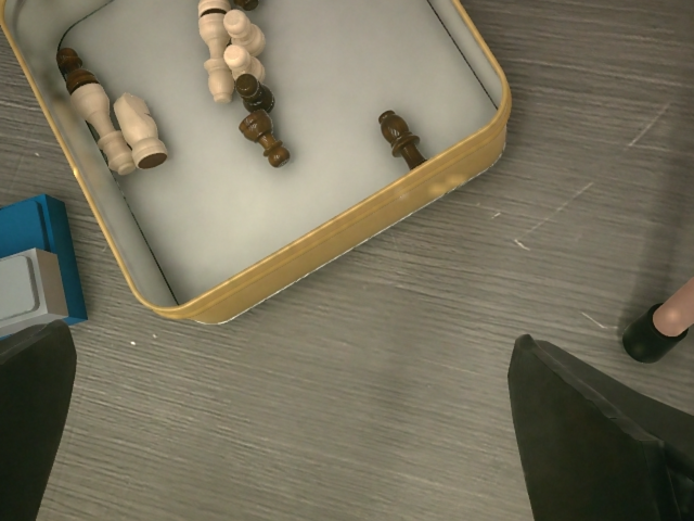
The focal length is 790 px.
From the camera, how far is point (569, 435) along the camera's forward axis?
0.385 ft

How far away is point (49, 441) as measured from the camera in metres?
0.139

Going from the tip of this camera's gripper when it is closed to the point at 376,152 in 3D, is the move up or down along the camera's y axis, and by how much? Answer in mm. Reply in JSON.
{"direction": "up", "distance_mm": 64}

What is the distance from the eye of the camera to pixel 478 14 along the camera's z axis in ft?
1.283

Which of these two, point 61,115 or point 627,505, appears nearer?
point 627,505

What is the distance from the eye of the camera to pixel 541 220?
0.370 metres

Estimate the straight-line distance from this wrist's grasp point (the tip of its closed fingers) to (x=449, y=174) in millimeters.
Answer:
219

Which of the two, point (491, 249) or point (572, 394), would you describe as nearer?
point (572, 394)

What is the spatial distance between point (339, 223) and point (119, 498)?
0.178m

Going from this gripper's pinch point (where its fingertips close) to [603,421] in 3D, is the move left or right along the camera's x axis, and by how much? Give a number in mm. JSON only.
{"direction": "right", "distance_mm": 45}

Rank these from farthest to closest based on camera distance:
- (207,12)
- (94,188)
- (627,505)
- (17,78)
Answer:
(17,78) → (207,12) → (94,188) → (627,505)

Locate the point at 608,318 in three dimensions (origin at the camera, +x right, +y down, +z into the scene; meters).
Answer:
(0.119, 0.026, 0.358)

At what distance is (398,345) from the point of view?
0.373m

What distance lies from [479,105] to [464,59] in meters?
0.025

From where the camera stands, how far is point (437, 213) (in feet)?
1.244

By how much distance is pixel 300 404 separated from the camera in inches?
14.81

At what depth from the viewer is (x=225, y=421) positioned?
1.251 ft

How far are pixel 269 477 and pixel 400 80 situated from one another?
0.656ft

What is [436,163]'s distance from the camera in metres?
0.326

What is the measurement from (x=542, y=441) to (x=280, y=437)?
0.258 meters

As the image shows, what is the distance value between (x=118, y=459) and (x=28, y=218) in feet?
0.414

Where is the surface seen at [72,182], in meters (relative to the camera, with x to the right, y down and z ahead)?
(-0.144, -0.041, 0.415)

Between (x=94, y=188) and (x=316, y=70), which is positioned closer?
(x=94, y=188)

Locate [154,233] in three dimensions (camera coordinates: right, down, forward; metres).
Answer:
(-0.096, -0.013, 0.395)

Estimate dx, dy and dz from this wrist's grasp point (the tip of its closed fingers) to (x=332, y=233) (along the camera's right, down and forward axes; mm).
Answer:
(5, -23, 192)

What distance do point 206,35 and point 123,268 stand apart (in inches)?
5.08

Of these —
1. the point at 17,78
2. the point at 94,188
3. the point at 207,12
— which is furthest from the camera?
the point at 17,78
